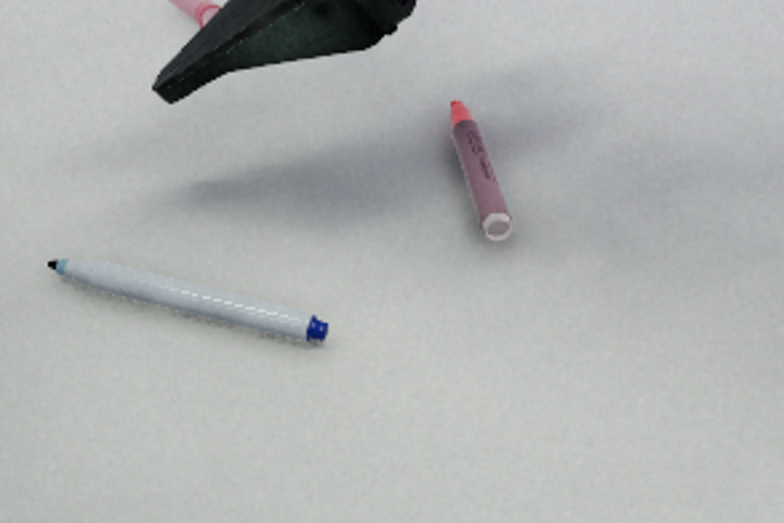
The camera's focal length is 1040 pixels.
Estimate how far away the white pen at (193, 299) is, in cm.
32.5
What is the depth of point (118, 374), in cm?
28.9
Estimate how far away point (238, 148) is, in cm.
40.4
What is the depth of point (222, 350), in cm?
30.3
